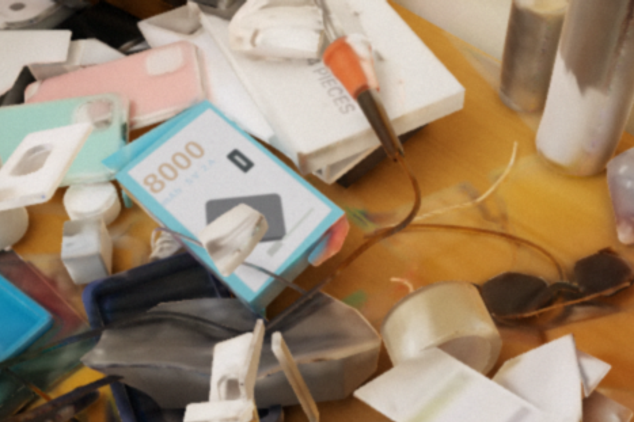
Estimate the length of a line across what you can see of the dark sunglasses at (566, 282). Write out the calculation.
Actual span ≈ 12.2 cm
Edges: (486, 302), (631, 266)
Span in the image = sqrt((631 - 486)^2 + (302 - 266)^2) = 149 px
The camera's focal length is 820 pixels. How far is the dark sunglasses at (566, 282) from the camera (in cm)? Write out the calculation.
Distance = focal length * actual span / span in the image = 820 * 12.2 / 149 = 67.1 cm
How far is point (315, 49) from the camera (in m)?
0.683
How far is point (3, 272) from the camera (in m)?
0.660
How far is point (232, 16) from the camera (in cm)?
73.9
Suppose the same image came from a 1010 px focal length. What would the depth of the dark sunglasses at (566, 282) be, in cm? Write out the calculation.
Distance = focal length * actual span / span in the image = 1010 * 12.2 / 149 = 82.7 cm
